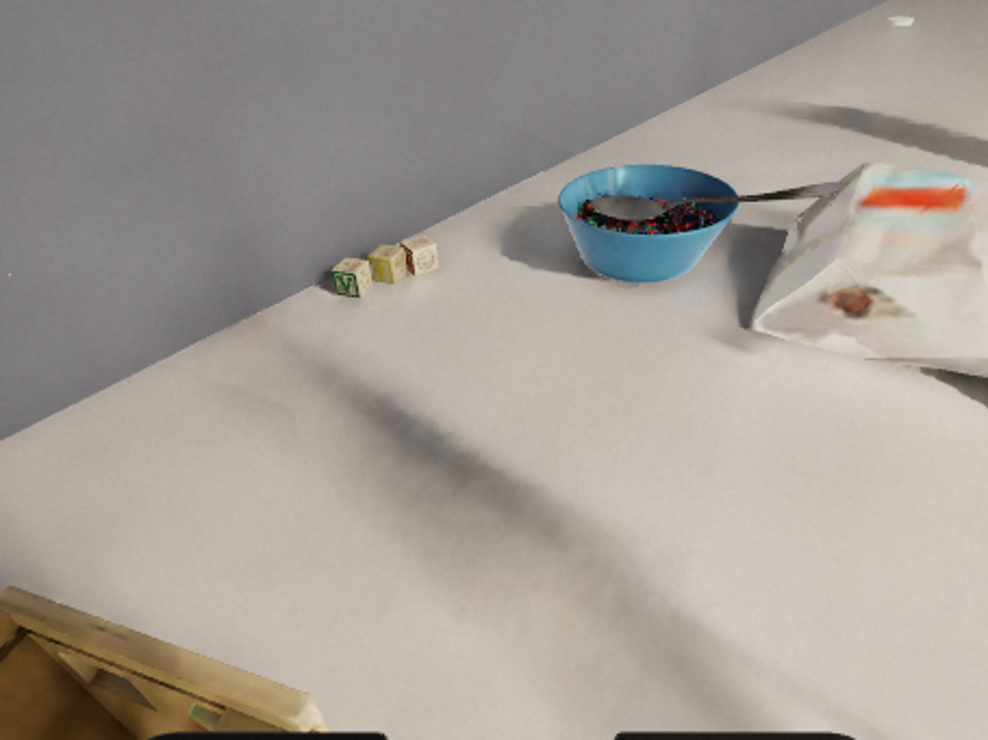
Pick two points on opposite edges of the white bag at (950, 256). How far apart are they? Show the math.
Real size ≈ 16.5 cm
Edge pixels: (910, 366), (977, 186)
Apparent size = √((977 - 910)² + (366 - 186)²) = 192 px
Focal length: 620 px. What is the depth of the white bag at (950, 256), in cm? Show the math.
Distance from the camera = focal length · real size / apparent size = 620 · 16.5 / 192 = 53.3 cm
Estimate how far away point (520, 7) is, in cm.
71.6
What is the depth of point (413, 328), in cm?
61.1
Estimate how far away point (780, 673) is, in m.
0.335
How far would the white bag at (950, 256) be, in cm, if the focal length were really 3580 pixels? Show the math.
Distance from the camera = focal length · real size / apparent size = 3580 · 16.5 / 192 = 307.7 cm
